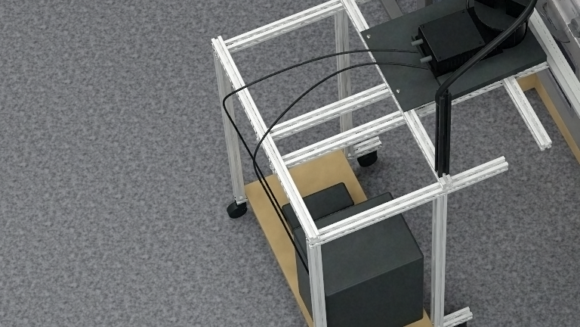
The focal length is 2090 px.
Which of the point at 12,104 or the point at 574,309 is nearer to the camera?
the point at 574,309

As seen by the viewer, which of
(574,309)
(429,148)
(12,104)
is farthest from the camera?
(12,104)

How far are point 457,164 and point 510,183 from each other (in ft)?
0.399

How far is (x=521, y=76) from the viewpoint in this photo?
12.592ft

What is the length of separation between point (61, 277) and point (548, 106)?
110.1 cm

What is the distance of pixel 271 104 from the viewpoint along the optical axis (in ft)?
14.948

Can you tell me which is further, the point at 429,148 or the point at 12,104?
the point at 12,104

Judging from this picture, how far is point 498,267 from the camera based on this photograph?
14.187ft

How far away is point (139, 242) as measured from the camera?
439.6 cm

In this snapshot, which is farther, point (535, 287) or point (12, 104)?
point (12, 104)

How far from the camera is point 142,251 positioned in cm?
438.5

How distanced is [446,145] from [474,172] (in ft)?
0.455

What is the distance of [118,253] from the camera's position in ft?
14.389

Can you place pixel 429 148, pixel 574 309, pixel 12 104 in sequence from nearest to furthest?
pixel 429 148
pixel 574 309
pixel 12 104

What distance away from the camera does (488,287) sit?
14.114 ft

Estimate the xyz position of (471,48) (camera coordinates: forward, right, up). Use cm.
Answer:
(376.4, 32.6, 20.7)

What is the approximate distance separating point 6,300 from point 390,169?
85.5 cm

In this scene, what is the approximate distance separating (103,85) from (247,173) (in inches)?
15.58

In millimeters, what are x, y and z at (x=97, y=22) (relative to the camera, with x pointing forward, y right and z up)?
(4690, -432, 315)

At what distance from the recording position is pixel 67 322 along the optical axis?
169.61 inches

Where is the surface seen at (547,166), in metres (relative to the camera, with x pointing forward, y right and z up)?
(4.441, 0.547, -0.007)

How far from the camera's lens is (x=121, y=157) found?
14.783 feet

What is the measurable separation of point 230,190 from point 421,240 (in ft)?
1.385
